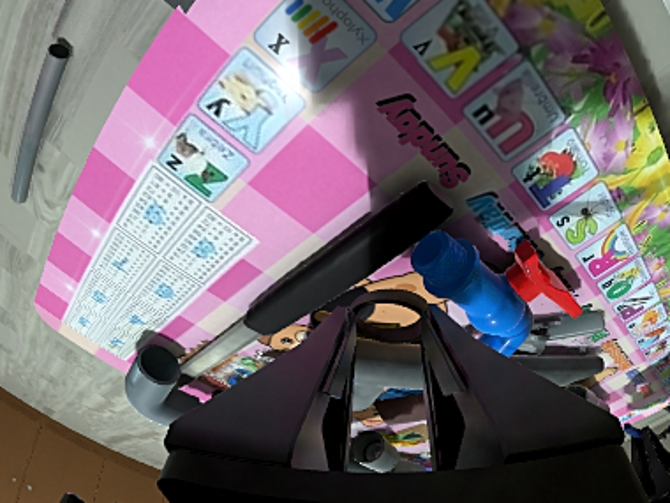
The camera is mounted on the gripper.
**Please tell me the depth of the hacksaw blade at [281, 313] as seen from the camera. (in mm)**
199 millimeters.

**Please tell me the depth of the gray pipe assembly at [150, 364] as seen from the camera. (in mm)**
268 millimeters.

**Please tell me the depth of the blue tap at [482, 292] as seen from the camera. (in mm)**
158 millimeters.

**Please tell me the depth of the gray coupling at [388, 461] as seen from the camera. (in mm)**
334 millimeters.

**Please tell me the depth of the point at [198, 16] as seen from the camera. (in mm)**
110 millimeters.

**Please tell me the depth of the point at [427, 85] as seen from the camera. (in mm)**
121 millimeters.

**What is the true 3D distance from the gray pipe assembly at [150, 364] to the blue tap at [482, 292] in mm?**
233 millimeters.

